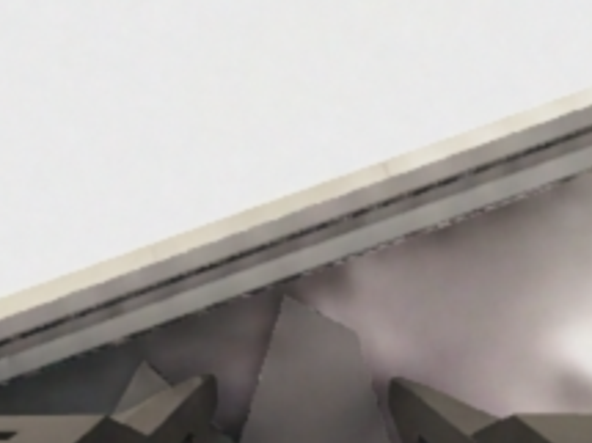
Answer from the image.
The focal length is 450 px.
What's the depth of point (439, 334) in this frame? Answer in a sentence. The estimated depth of point (439, 334) from the camera is 156 millimeters.
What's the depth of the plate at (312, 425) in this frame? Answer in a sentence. The estimated depth of the plate at (312, 425) from the camera is 146 millimeters.
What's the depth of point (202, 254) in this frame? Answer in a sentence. The estimated depth of point (202, 254) from the camera is 144 millimeters.
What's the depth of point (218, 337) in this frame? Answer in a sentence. The estimated depth of point (218, 337) from the camera is 158 millimeters.
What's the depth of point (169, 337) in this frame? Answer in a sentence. The estimated depth of point (169, 337) from the camera is 158 millimeters.
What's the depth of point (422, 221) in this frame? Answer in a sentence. The estimated depth of point (422, 221) from the camera is 145 millimeters.
